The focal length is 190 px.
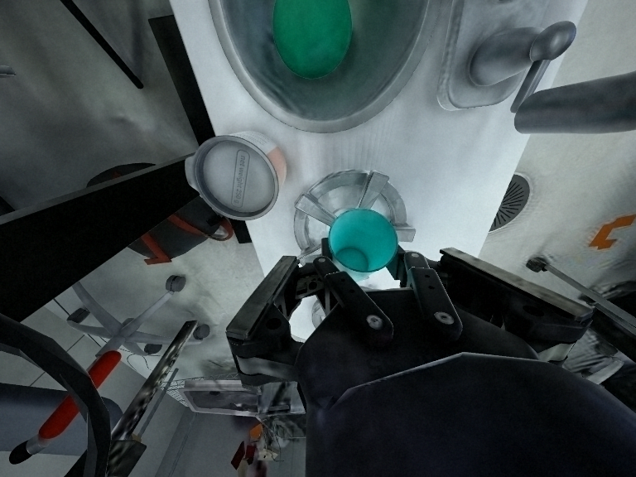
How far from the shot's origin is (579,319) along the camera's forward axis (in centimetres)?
6.9

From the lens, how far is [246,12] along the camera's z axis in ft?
0.523

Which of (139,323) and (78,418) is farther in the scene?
(139,323)

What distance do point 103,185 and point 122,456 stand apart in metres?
0.310

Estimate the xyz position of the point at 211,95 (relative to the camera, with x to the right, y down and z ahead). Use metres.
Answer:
(-0.092, -0.124, 0.167)

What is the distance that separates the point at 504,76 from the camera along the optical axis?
0.132m

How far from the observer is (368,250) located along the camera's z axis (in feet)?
0.614

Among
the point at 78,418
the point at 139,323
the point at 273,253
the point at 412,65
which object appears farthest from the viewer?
the point at 139,323

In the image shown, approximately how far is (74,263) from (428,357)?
1.151 ft

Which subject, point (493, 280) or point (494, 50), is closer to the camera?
point (493, 280)

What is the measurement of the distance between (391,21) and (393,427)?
26.5 centimetres

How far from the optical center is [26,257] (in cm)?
18.6

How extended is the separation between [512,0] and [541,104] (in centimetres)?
11.0

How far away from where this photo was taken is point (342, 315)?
0.270 feet

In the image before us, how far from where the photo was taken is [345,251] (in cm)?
20.1

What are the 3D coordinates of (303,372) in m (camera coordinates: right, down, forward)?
(-0.005, 0.044, 0.063)

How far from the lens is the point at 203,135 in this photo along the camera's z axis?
0.546 m
